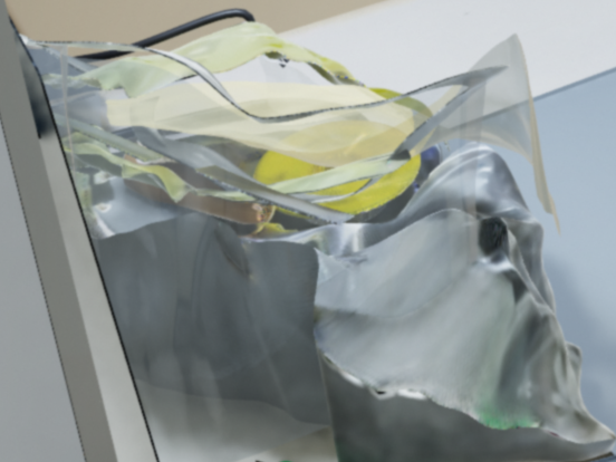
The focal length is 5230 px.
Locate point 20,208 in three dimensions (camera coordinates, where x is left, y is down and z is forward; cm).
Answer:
(10.9, -0.9, 198.0)

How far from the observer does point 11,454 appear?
2037 millimetres

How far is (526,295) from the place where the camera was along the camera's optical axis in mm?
2367

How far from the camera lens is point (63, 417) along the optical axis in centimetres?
203.6

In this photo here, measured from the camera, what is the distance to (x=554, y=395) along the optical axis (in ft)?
7.79

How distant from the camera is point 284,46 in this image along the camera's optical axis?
251.5 cm

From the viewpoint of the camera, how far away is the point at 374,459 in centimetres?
236.2

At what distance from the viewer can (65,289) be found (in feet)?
6.57

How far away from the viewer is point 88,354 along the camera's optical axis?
2021 millimetres

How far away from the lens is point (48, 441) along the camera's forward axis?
80.30 inches
